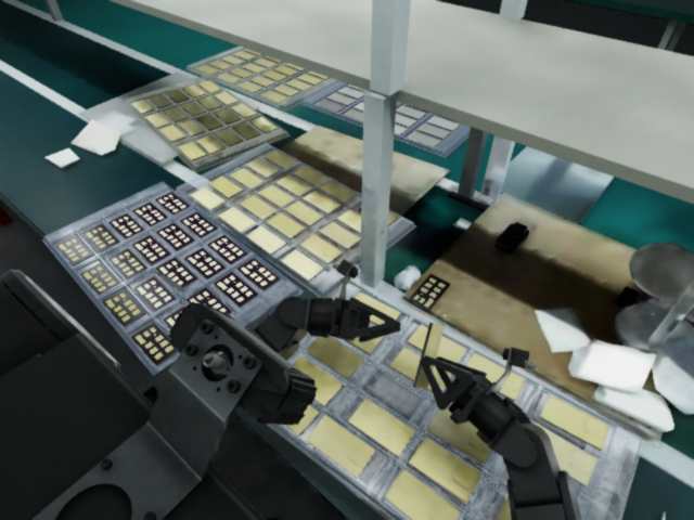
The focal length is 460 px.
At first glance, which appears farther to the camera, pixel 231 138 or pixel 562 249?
pixel 231 138

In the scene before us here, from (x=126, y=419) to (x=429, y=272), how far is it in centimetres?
89.5

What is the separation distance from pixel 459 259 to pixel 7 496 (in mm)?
1011

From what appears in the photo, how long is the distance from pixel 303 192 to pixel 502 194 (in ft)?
1.887

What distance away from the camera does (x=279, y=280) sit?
107.3 centimetres

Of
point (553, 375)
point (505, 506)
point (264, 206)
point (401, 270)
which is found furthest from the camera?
point (264, 206)

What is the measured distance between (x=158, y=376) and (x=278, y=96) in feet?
4.400

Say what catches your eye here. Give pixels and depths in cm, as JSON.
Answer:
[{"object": "brown board", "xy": [489, 275], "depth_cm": 109.9}, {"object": "clear plastic tray", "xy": [407, 405], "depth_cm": 81.8}]

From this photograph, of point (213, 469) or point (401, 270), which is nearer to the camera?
point (213, 469)

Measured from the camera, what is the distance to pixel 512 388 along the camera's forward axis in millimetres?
834

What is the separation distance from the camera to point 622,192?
134.5cm

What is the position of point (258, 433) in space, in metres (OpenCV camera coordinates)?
(-0.160, 0.316, 0.835)

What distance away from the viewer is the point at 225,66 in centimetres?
199.2

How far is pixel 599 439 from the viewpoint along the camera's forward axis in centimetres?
76.6

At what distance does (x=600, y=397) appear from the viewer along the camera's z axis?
2.839 ft

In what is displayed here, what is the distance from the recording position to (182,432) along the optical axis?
0.854 ft

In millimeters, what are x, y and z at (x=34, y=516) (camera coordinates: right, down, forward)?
(-165, 135, 243)

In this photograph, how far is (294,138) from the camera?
1580 mm
